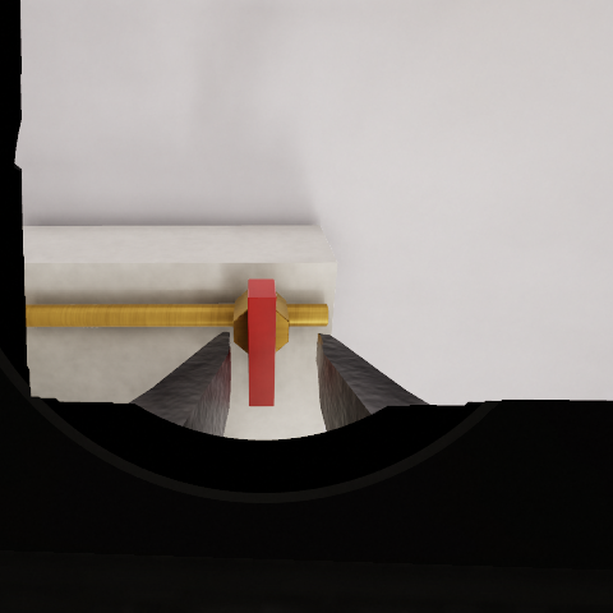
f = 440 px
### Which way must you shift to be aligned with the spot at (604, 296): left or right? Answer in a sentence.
The spot at (604, 296) is positioned to the gripper's right.

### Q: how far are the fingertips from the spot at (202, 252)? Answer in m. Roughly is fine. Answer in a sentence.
The spot at (202, 252) is located 0.05 m from the end effector's fingertips.

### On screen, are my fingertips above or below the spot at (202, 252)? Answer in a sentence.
In the camera image, the fingertips are below the spot at (202, 252).

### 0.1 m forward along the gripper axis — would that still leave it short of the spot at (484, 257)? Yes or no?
no

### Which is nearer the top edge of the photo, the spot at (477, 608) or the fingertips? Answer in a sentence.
The fingertips are closer to the top edge than the spot at (477, 608).

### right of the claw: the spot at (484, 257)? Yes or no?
yes

